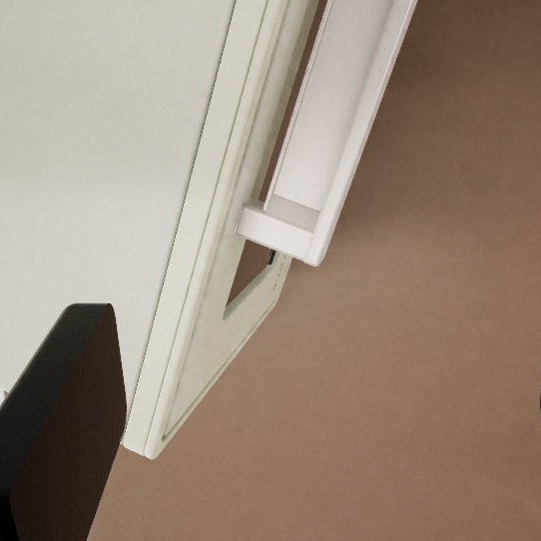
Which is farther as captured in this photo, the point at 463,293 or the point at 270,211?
the point at 463,293

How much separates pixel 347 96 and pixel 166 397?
0.366 ft

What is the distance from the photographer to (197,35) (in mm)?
165

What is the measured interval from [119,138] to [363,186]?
21.5 cm

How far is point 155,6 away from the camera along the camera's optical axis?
166mm

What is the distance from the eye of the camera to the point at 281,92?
193mm

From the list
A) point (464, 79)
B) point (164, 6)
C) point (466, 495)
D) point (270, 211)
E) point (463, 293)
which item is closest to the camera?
point (164, 6)

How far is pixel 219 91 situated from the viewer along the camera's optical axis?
0.167 meters

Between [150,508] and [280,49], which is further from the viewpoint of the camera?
[150,508]

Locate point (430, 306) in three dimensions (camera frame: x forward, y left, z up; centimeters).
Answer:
(37.9, -10.0, -2.3)

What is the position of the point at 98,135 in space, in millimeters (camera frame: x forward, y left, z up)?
(181, 51, 40)

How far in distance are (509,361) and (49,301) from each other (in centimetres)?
28.4

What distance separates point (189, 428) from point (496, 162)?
28.3 cm

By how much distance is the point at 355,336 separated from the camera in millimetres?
398

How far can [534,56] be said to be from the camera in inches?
12.81

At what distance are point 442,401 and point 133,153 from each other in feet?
0.950

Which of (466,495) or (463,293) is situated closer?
(463,293)

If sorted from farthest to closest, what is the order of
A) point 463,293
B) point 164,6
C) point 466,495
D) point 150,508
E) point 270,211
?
point 150,508, point 466,495, point 463,293, point 270,211, point 164,6

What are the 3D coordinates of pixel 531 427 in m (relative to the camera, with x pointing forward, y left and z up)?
(0.384, -0.166, -0.100)

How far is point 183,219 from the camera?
18.1 centimetres

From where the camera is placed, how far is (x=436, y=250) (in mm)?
368

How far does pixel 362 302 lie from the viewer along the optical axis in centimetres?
39.0

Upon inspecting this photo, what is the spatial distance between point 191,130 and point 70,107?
1.51 inches
